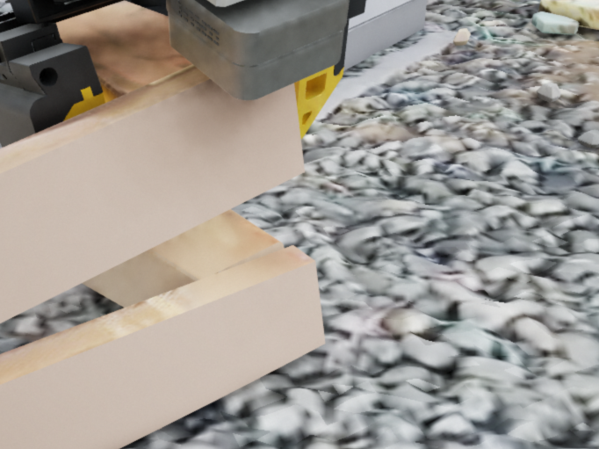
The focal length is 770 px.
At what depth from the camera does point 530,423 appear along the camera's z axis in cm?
31.3

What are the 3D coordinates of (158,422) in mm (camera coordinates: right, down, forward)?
(-55, 77, 300)

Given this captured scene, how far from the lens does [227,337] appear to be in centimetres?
30.4

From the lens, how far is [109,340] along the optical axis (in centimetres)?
27.1

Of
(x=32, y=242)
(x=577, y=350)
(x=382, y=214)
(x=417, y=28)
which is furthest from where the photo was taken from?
(x=417, y=28)

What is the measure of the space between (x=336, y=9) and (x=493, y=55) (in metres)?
0.509

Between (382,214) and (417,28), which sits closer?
(382,214)

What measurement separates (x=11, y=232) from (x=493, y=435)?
0.197 metres

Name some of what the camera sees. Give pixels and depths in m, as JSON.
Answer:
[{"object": "pale mint foam scrap", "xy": [550, 23], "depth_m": 0.732}]

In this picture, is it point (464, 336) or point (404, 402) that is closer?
point (404, 402)

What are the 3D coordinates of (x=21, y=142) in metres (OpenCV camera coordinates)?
(-0.085, -0.025, 0.237)

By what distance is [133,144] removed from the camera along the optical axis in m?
0.245

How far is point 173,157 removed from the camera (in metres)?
0.255

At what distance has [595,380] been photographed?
0.333 m

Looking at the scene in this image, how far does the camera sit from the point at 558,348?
35.4cm

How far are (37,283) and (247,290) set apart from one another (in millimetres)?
84

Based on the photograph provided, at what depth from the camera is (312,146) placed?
0.530 m

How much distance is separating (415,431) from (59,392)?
5.49 inches
